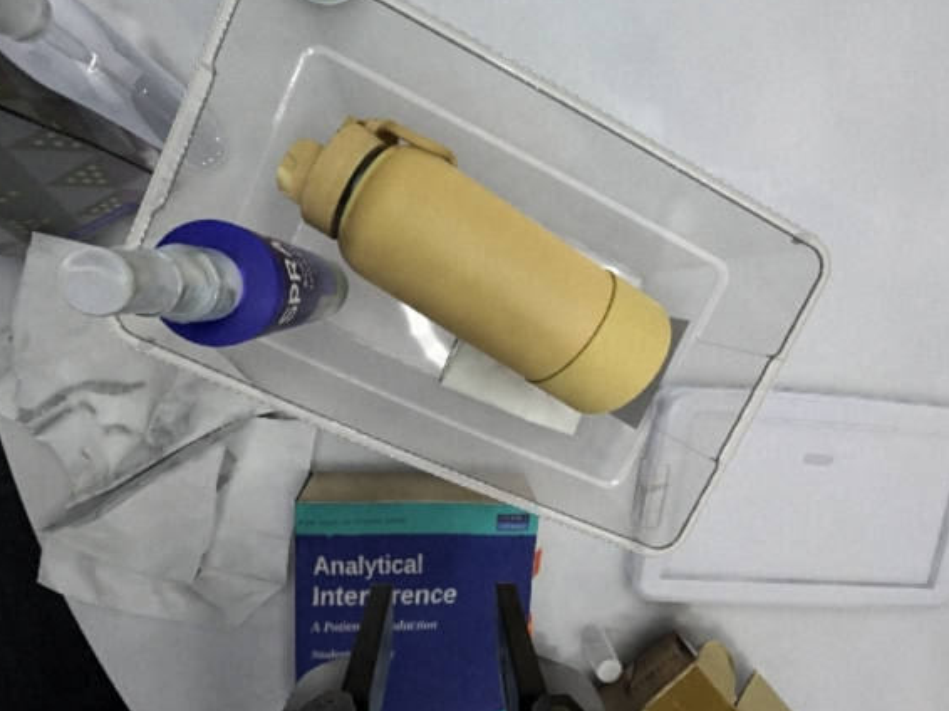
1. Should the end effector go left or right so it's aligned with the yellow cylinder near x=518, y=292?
right
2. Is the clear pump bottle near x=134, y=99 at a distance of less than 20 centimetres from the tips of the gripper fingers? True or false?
false
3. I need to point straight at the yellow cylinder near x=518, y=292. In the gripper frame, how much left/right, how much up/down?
right: 2 inches, up: 5 inches
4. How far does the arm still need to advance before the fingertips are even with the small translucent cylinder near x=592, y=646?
approximately 8 inches
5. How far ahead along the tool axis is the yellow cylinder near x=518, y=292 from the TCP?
approximately 3 inches
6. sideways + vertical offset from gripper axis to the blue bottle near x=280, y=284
left: 3 inches, up: 4 inches
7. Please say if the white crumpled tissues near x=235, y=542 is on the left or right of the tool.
left
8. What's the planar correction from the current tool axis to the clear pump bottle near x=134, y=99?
left: 6 inches, up: 9 inches
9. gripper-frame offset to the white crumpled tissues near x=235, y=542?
left: 7 inches, down: 3 inches, forward: 7 inches
